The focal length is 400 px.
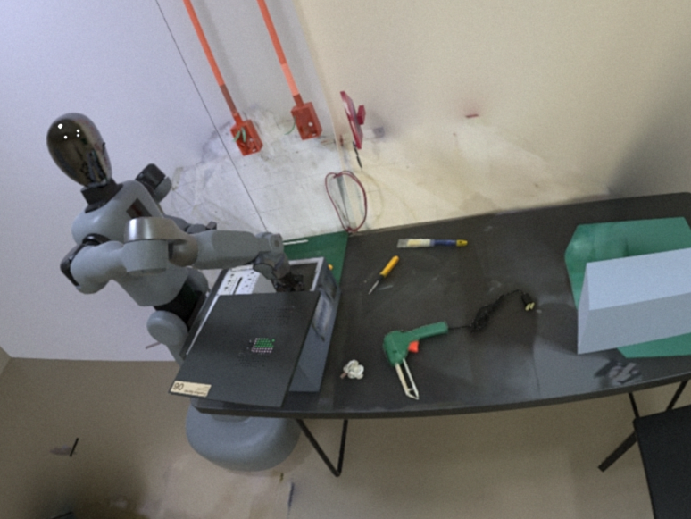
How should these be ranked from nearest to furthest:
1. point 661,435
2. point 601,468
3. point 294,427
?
point 661,435, point 601,468, point 294,427

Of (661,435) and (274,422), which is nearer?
(661,435)

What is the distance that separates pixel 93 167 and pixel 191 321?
1.971ft

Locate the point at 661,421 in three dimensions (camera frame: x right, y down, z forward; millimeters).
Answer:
(1045, 523, 950)

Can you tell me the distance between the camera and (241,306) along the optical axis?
1117 mm

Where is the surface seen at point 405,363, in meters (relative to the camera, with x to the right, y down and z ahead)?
(0.156, 0.267, 1.000)

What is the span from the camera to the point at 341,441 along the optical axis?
1.688 m

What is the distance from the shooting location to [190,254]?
2.627 feet

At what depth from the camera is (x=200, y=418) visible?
5.481 feet

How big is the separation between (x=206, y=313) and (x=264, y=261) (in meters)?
0.298

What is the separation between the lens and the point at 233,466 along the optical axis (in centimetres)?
158.4

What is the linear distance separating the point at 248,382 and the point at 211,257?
0.306 meters

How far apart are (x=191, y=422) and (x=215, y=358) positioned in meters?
0.935

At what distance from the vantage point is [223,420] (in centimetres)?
160.9

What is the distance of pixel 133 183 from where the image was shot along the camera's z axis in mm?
1077

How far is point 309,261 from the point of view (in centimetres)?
120.0

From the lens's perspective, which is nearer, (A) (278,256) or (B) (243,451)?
(A) (278,256)
